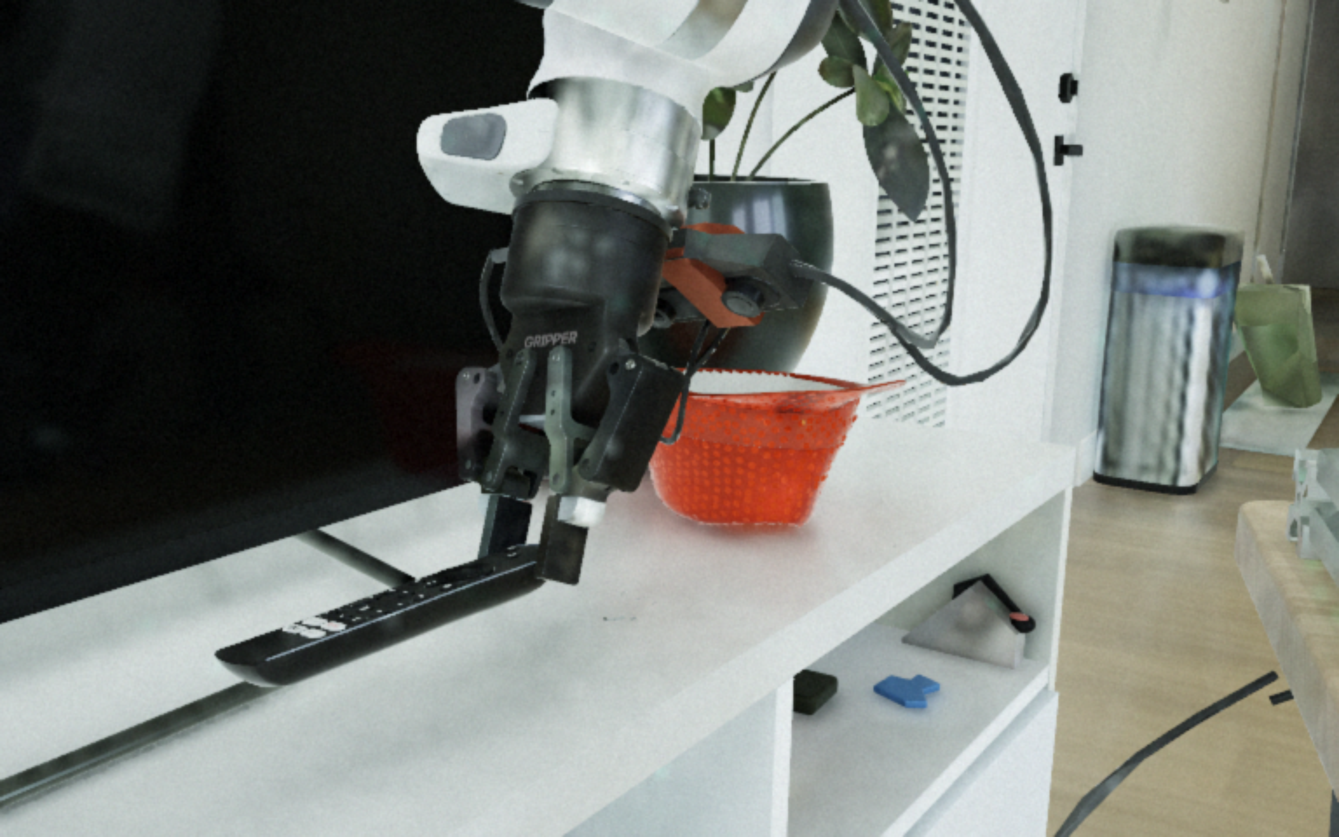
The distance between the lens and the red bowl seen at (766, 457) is 34.1 inches.
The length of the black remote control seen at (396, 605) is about 5.4 inches.
